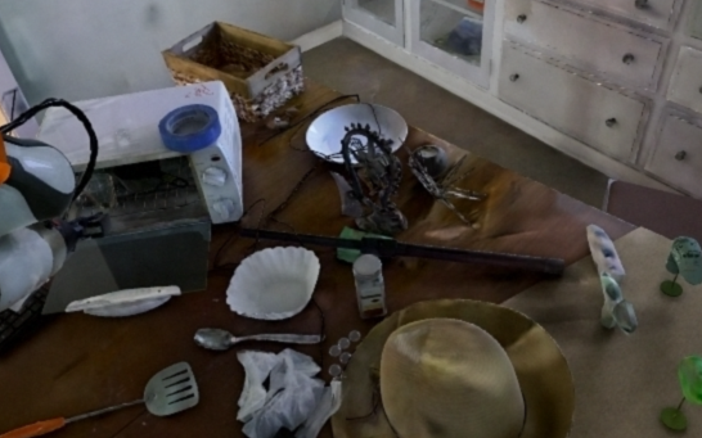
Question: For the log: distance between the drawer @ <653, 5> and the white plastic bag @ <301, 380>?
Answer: approx. 1.65 meters

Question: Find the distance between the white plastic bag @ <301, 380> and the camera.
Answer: approx. 0.90 meters

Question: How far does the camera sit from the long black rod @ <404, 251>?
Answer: approx. 1.05 meters

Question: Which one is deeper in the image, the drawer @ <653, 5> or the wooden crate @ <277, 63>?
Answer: the drawer

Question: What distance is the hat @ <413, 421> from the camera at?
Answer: approx. 0.75 meters

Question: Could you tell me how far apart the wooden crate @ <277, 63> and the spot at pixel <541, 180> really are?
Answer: approx. 1.32 meters

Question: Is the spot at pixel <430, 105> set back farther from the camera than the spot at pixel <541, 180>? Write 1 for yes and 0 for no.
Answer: 1

